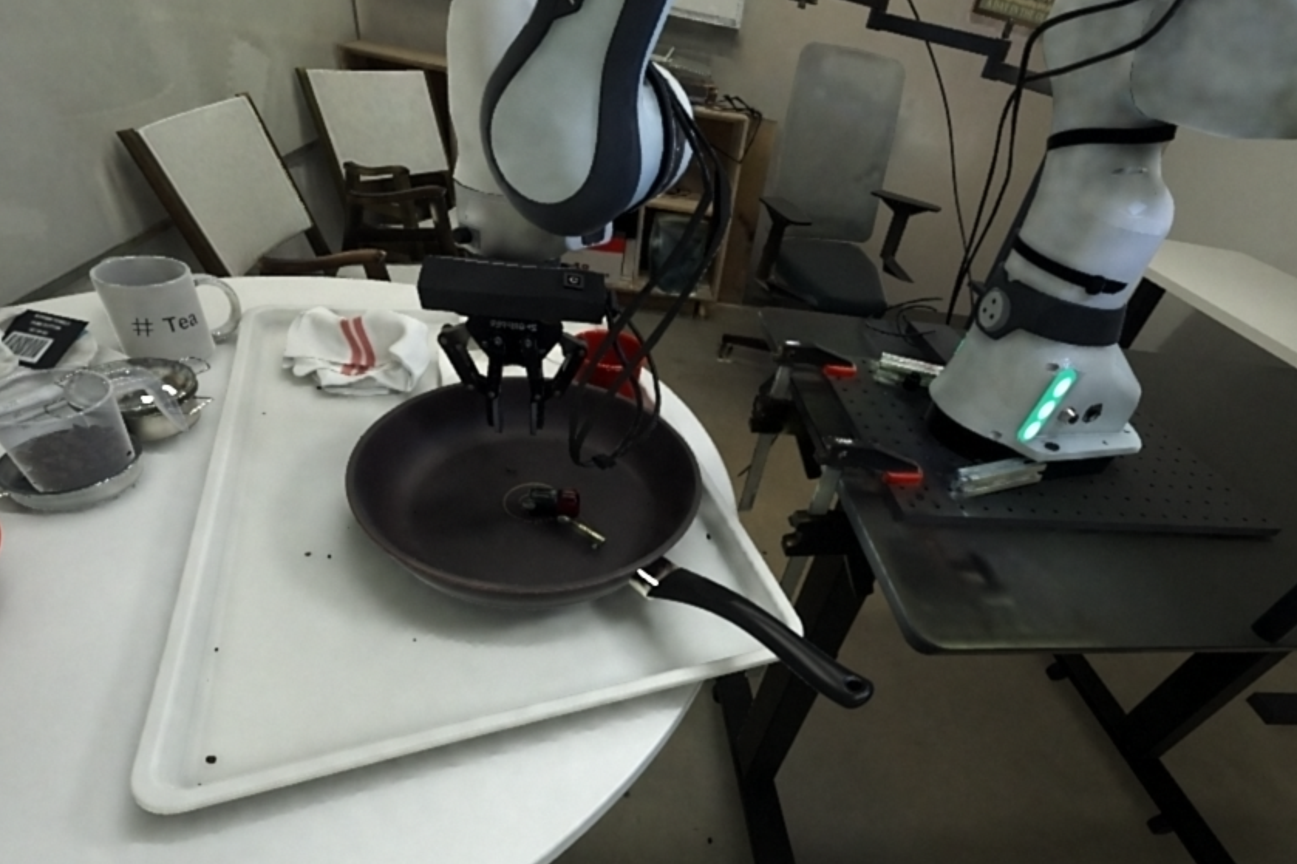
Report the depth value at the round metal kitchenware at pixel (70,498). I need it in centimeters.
52.1
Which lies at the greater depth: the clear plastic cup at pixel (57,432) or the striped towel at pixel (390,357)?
striped towel
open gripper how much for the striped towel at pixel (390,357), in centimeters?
9.5
